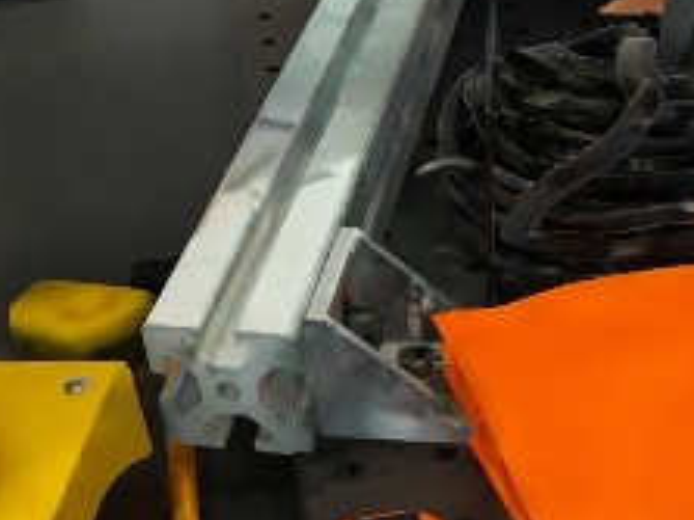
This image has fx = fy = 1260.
<question>camera to the black cable coil at x=577, y=73 distance pls
I need it in centimetres. Round it.</question>
<answer>36 cm.</answer>
<question>what is distance of the thin orange rod at x=185, y=515 to the camera
I need it in centimetres. Round it.</question>
<answer>32 cm.</answer>
<question>What is the direct line distance between the black cable coil at x=577, y=73 and the surface at x=73, y=400? I need it in centimetres. Round it.</question>
<answer>17 cm.</answer>
<question>In three-dimensional space, how far apart are the thin orange rod at x=185, y=515 and the surface at x=160, y=48? I need it in centimetres. Round it.</question>
<answer>29 cm.</answer>
<question>For this image, determine the depth of the surface at x=73, y=400. I need it in centimetres. Round it.</question>
<answer>28 cm.</answer>
<question>If you stretched a string from the surface at x=275, y=26 straight to the surface at x=244, y=17, how long would it be? I need it in centimetres. Round it.</question>
<answer>2 cm.</answer>
